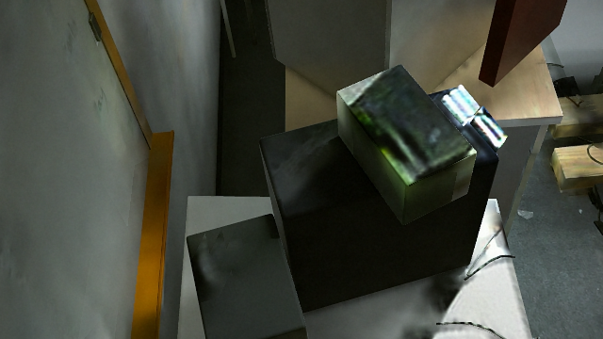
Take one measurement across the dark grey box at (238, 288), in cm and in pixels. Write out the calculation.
Real span: about 15.9 cm
Opposite edges: (197, 300), (291, 275)
Apparent span = sqrt((291 - 197)^2 + (300 - 275)^2) = 97 px
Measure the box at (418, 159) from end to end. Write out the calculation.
Real span: about 25.2 cm
Opposite edges: (362, 80), (449, 202)
Apparent span = sqrt((449 - 362)^2 + (202 - 80)^2) = 150 px
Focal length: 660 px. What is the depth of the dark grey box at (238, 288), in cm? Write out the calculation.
Distance from the camera = focal length * real span / apparent span = 660 * 15.9 / 97 = 108.2 cm
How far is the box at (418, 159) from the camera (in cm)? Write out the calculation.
Distance from the camera = focal length * real span / apparent span = 660 * 25.2 / 150 = 110.9 cm
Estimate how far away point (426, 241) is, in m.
1.332
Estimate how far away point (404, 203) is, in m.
1.042
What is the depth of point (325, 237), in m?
1.210
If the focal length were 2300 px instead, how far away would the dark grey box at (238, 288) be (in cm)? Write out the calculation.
Distance from the camera = focal length * real span / apparent span = 2300 * 15.9 / 97 = 377.0 cm
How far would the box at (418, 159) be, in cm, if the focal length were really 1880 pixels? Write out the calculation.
Distance from the camera = focal length * real span / apparent span = 1880 * 25.2 / 150 = 315.8 cm
